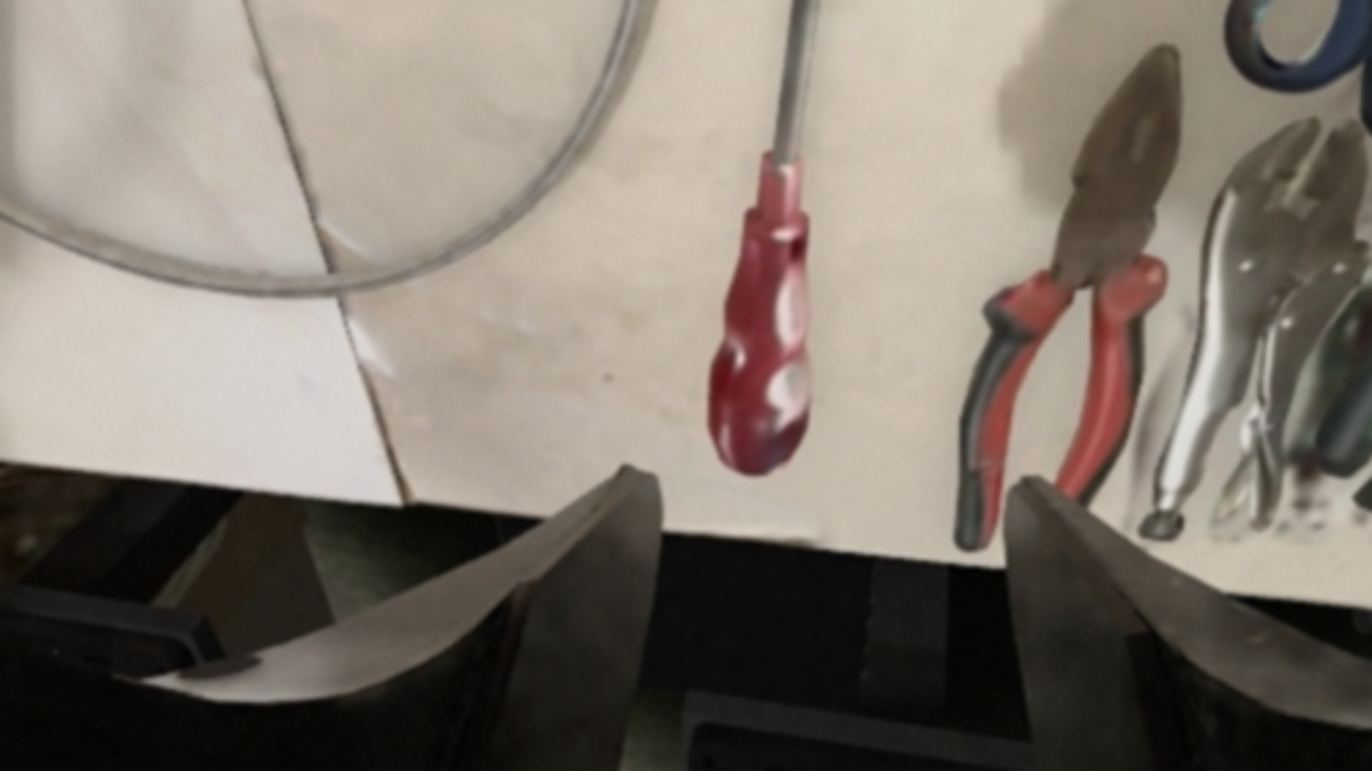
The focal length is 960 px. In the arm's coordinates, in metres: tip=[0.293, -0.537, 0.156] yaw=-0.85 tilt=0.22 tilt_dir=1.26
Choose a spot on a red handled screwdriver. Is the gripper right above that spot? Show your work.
Red handled screwdriver: pixel (774, 244)
Going straight down, the gripper lands at: (903, 51)
Error right in the image ≈ -0.035 m
Error up in the image ≈ -0.054 m
Image right, in the arm's axes = (cos(yaw), sin(yaw)) = (cos(-0.85), sin(-0.85)) = (0.660, -0.751)
Image up, in the arm's axes = (-sin(yaw), cos(yaw)) = (0.751, 0.660)
Move = error right × image right + error up × image up = -0.035 × (0.660, -0.751) + (-0.054) × (0.751, 0.660) = (-0.064, -0.009) m
Target = tip + move = (0.293, -0.537) + (-0.064, -0.009) = (0.229, -0.546) m
Length of the move = √((-0.064)² + (-0.009)²) = 0.065 m
Lined up (within 0.02 m)? 0.065 ≥ 0.02, so no
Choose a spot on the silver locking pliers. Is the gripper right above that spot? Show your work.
Silver locking pliers: pixel (1302, 266)
Going straight down, the gripper lands at: (903, 51)
Error right in the image ≈ 0.123 m
Error up in the image ≈ -0.058 m
Image right, in the arm's axes = (cos(yaw), sin(yaw)) = (cos(-0.85), sin(-0.85)) = (0.660, -0.751)
Image up, in the arm's axes = (-sin(yaw), cos(yaw)) = (0.751, 0.660)
Move = error right × image right + error up × image up = 0.123 × (0.660, -0.751) + (-0.058) × (0.751, 0.660) = (0.038, -0.131) m
Target = tip + move = (0.293, -0.537) + (0.038, -0.131) = (0.331, -0.668) m
Length of the move = √(0.038² + (-0.131)²) = 0.136 m
Lined up (within 0.02 m)? 0.136 ≥ 0.02, so no
